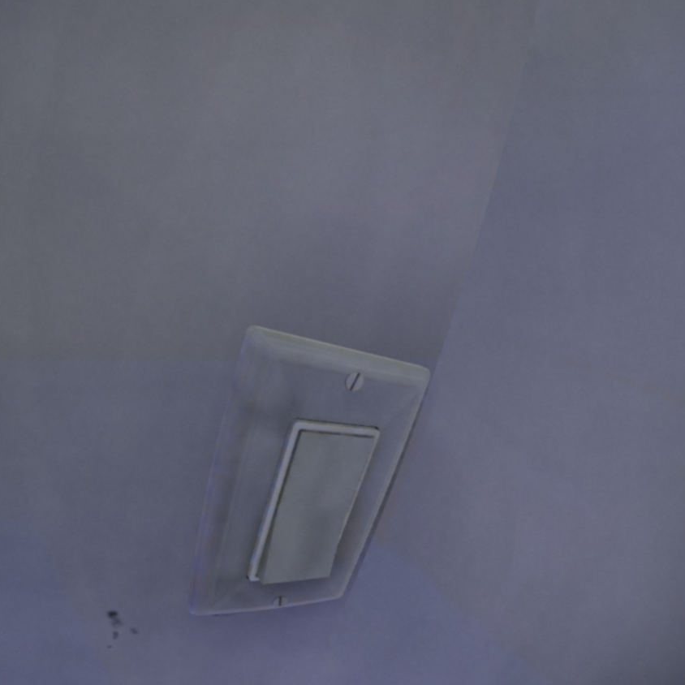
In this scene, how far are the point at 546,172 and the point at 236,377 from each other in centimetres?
12.9

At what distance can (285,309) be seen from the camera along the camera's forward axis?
0.380 feet

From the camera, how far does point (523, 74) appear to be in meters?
0.140

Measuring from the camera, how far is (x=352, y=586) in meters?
0.165

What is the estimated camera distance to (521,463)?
0.375ft

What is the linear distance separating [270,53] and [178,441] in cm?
11.4

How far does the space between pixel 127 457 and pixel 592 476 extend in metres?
0.133

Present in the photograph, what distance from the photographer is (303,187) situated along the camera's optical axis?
0.108m

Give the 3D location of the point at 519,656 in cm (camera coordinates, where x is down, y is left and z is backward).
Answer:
(10.3, -5.6, -9.3)

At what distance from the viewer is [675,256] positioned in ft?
0.274

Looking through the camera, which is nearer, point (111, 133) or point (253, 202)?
point (111, 133)

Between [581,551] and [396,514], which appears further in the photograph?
[396,514]

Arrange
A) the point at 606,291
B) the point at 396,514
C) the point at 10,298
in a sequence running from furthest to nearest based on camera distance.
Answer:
the point at 396,514
the point at 606,291
the point at 10,298

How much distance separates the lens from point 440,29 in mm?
115

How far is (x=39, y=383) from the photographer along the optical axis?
8.3cm

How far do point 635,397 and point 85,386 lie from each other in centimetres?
14.9

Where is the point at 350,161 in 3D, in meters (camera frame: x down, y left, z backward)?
(-0.055, -0.002, -0.113)
